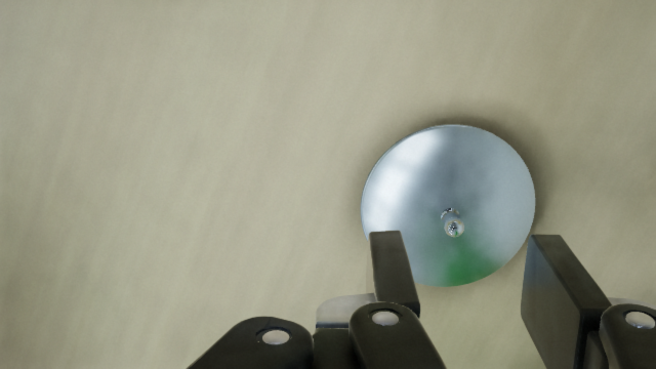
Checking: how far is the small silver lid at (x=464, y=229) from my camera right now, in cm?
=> 21.1 cm
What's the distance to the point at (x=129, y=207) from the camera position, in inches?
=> 8.9 in
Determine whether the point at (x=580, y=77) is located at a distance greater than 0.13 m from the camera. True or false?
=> true
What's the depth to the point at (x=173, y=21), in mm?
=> 206 mm
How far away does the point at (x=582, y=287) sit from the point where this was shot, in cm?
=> 14.1 cm
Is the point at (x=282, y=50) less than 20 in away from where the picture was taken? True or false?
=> true
